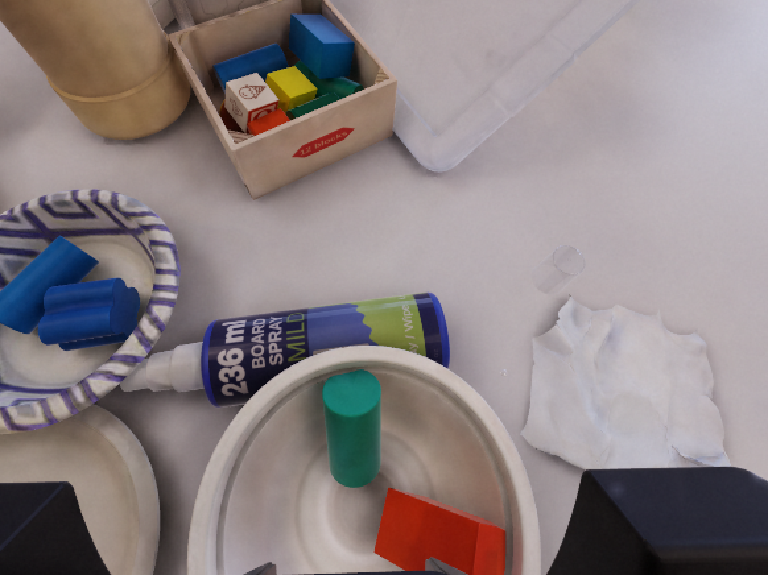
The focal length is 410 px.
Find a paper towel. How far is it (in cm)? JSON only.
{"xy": [618, 406], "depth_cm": 25.9}
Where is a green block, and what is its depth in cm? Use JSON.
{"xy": [359, 466], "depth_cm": 21.3}
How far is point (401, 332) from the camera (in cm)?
23.2
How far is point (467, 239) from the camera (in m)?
0.32
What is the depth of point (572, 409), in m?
0.26
